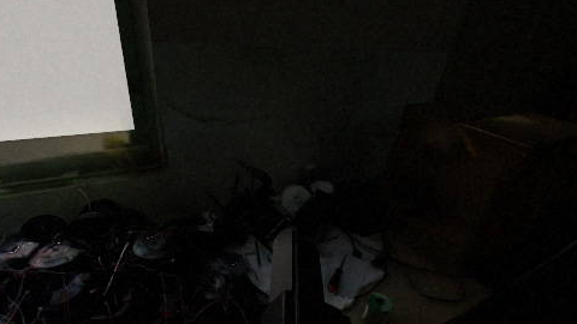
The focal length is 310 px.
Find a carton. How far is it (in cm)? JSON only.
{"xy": [460, 155], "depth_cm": 82.3}
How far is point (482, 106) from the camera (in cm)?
101.3
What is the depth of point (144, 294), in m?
0.684
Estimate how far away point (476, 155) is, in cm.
78.9
